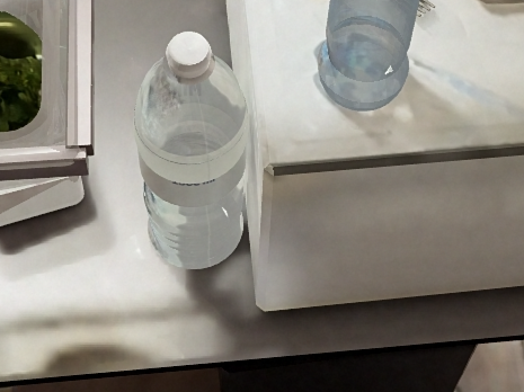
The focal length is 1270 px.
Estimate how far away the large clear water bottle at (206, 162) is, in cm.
106.8
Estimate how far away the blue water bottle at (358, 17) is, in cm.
90.9
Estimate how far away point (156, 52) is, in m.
1.338
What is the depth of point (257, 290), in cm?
114.5
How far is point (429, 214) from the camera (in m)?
1.046
